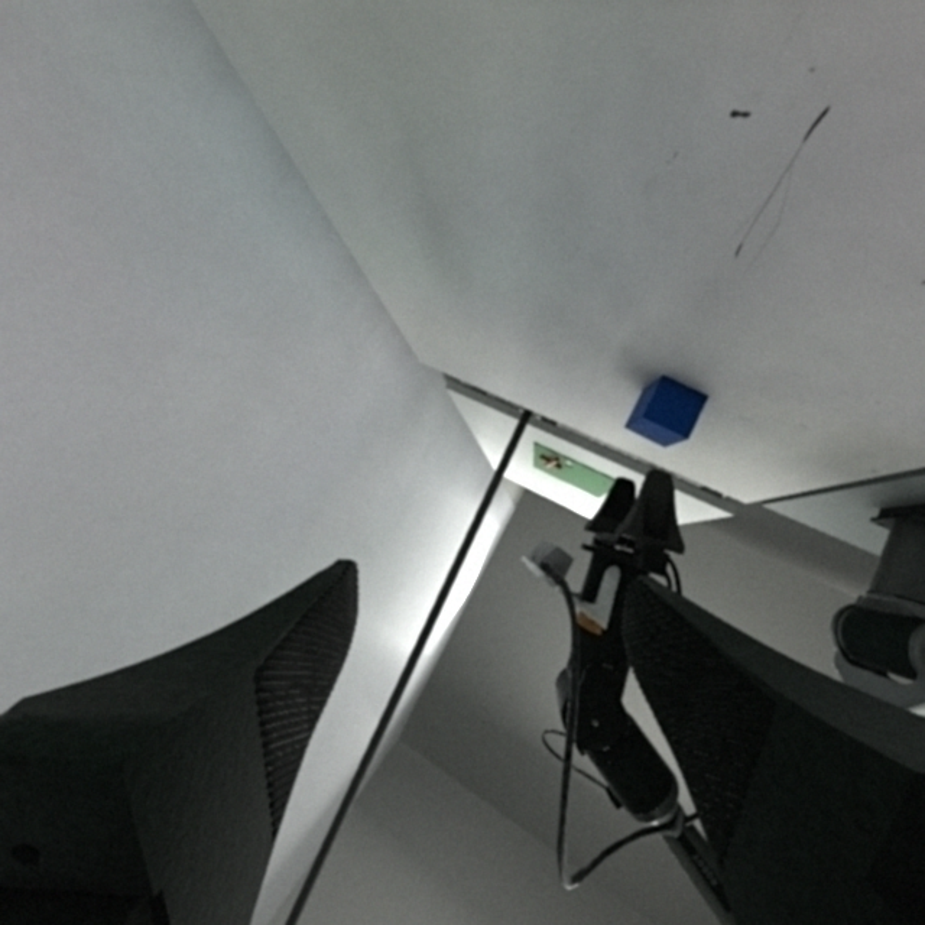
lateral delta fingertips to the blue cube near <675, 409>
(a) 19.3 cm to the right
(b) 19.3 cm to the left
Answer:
a
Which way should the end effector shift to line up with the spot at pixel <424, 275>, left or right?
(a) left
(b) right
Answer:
a
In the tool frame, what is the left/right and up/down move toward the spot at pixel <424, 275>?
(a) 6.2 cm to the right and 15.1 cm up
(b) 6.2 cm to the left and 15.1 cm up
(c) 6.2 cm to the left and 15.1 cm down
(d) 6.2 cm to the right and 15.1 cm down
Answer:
b
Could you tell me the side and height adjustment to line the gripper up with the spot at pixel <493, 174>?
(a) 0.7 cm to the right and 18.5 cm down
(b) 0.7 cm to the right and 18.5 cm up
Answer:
b
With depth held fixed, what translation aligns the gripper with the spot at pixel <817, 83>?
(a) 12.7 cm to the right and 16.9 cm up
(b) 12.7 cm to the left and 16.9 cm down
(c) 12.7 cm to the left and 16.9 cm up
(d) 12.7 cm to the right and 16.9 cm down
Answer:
a
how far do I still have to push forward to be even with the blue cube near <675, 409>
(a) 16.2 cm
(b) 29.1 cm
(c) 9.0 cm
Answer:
b
